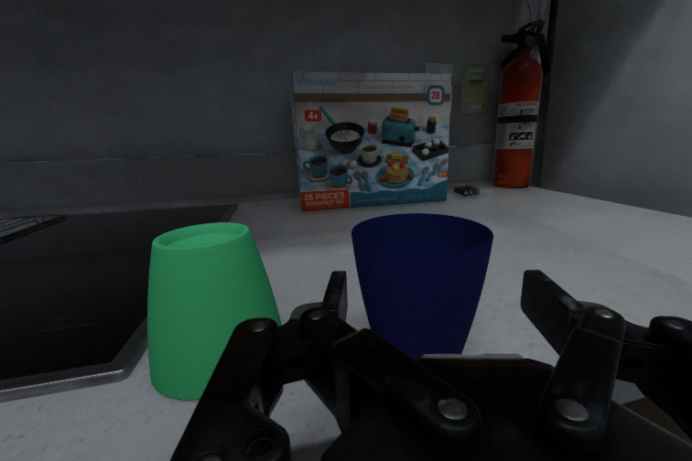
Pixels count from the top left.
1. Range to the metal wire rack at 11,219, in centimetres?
55.3 centimeters
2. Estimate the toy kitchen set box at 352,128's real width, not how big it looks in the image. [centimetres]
28.5 centimeters
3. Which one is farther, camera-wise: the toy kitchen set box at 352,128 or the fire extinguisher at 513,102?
the fire extinguisher
